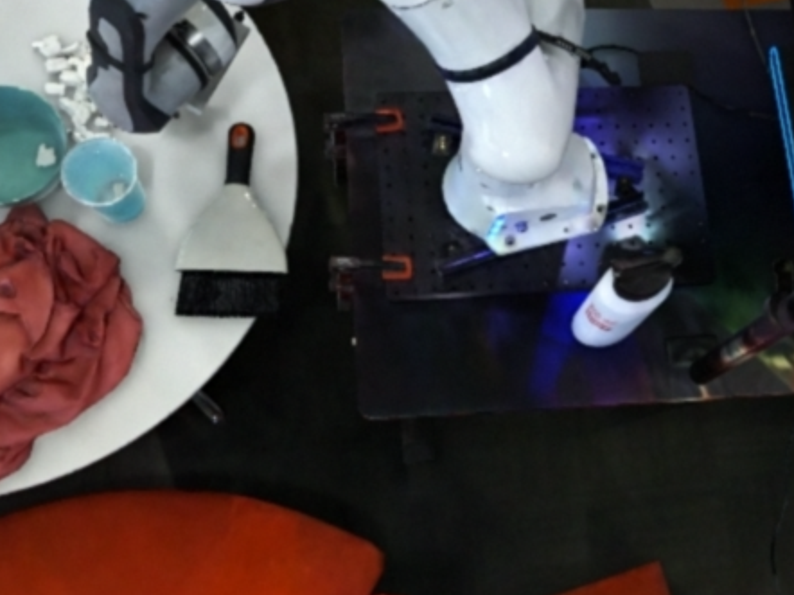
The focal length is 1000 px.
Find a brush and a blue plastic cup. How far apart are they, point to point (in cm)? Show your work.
Brush: pixel (230, 247), depth ≈ 138.1 cm
Blue plastic cup: pixel (88, 164), depth ≈ 134.0 cm
Gap across the image ≈ 20.7 cm
Depth gap = 138.1 − 134.0 = 4.1 cm
Distance = √(gap across the image² + depth gap²) = √(20.7² + 4.1²) = 21.1 cm
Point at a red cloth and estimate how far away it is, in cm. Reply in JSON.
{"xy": [0, 347], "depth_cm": 125.0}
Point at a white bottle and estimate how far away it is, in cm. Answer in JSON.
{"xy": [595, 319], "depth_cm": 124.3}
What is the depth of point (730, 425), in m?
2.237
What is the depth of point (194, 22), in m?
1.123
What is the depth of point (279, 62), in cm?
229.4
